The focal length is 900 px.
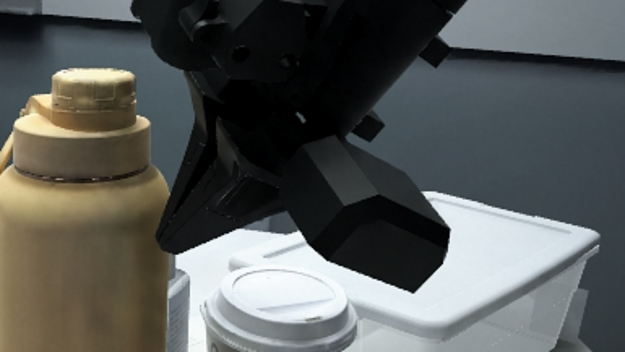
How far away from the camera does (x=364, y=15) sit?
0.33m

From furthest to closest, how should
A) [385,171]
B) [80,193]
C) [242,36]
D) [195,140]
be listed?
[80,193]
[195,140]
[385,171]
[242,36]

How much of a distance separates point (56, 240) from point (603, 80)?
181.7 centimetres

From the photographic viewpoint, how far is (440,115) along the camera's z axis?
2125 millimetres

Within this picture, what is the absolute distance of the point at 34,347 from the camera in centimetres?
44.2

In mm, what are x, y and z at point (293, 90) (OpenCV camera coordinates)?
(-7, -32, 331)

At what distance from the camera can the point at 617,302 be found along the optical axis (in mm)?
2163

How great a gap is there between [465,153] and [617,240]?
415 mm

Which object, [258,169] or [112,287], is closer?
[258,169]

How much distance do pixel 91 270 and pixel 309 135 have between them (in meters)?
0.14

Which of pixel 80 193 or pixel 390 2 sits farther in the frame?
pixel 80 193

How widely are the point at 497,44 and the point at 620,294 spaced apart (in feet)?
2.21

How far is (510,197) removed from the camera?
2.14m

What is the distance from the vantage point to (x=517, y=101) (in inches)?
82.23

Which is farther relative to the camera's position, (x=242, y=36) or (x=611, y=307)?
(x=611, y=307)

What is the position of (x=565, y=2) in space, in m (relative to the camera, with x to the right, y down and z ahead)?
(0.561, -0.385, 1.996)

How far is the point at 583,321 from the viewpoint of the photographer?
218.8 centimetres

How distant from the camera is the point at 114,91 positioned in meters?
0.43

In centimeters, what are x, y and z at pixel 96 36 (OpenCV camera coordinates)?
(-53.1, -34.3, 221.4)

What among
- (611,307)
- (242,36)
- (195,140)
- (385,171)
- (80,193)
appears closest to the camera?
(242,36)

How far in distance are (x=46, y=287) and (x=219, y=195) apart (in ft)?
0.40

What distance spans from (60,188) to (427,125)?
69.19 inches

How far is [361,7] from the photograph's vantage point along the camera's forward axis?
0.33 meters
